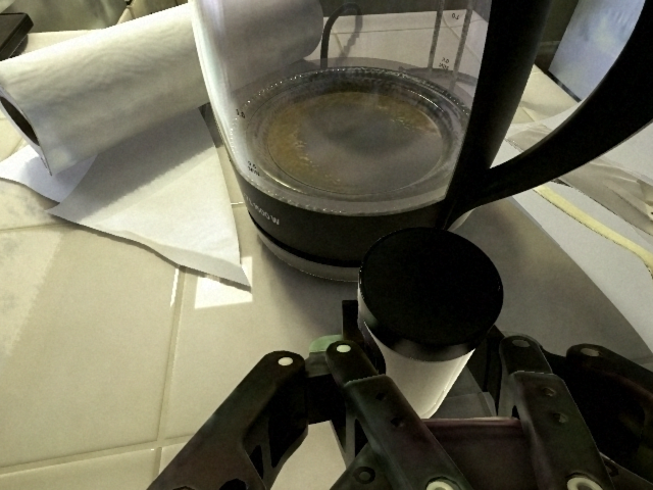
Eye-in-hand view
Estimate the camera's range to the spot at pixel (510, 391).
Options: 5.6 cm | 10.0 cm
Answer:
10.0 cm
Work out how far the spot at pixel (555, 409) is from the camera's viewpoint.
Options: 13.2 cm | 8.3 cm
Answer:
8.3 cm
What distance is the white paper towel roll seen at (116, 84) from the camera at?
Options: 65.0 cm | 100.7 cm | 27.1 cm | 42.0 cm
Answer:
27.1 cm
Guess how far the spot at pixel (408, 310) is from the lens.
Options: 17.3 cm | 11.0 cm
Answer:
11.0 cm
Distance of the spot at pixel (211, 421) from the lens?
Options: 9.0 cm | 18.3 cm | 37.0 cm
Answer:
9.0 cm
From the spot at pixel (143, 273), how far is the white paper towel roll seen at (116, 84)?
Options: 114.0 cm | 56.8 cm | 14.1 cm | 28.3 cm
Answer:
14.1 cm
